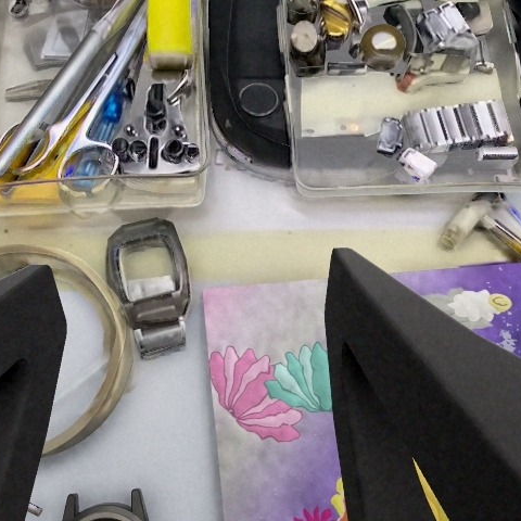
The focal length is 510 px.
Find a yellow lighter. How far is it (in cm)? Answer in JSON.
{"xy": [165, 21], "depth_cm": 24.1}
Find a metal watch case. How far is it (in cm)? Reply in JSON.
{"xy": [172, 312], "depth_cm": 21.7}
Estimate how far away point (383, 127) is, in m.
0.23
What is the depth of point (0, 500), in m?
0.07
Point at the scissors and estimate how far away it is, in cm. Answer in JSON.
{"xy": [119, 62], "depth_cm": 25.1}
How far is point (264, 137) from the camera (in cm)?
23.9
